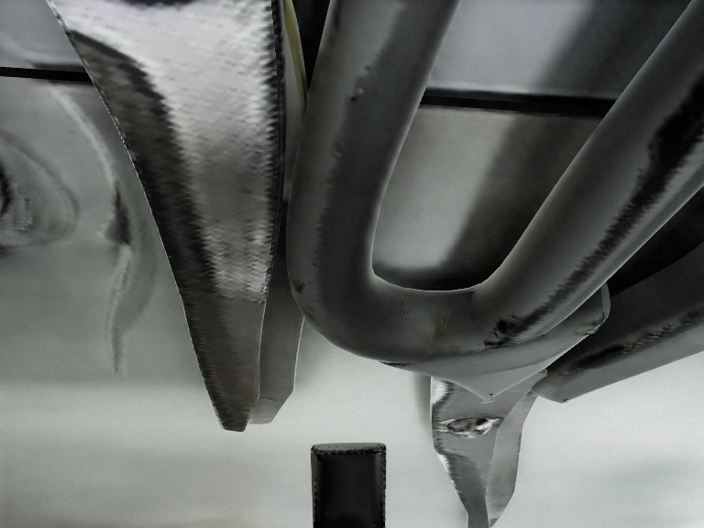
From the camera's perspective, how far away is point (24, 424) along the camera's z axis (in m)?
0.153

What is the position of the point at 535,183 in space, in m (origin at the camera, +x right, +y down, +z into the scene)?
(0.022, -0.009, 0.094)

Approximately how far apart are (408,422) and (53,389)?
2.56 inches

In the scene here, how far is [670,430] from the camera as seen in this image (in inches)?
6.17

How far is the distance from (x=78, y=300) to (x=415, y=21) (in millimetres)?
76

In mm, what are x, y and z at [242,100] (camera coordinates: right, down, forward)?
(-9, -14, 67)

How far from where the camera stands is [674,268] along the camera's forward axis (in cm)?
9.7

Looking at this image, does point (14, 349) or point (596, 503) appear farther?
point (596, 503)

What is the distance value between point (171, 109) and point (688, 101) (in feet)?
0.139

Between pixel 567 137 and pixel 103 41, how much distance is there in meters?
0.050

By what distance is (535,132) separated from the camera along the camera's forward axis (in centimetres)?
8.6

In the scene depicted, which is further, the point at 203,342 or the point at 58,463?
the point at 58,463

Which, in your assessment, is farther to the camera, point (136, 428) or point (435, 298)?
point (136, 428)

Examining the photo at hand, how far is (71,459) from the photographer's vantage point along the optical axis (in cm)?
16.9

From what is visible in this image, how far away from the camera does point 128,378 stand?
13.6 centimetres

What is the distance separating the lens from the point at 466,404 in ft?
0.418

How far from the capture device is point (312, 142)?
7.1 cm
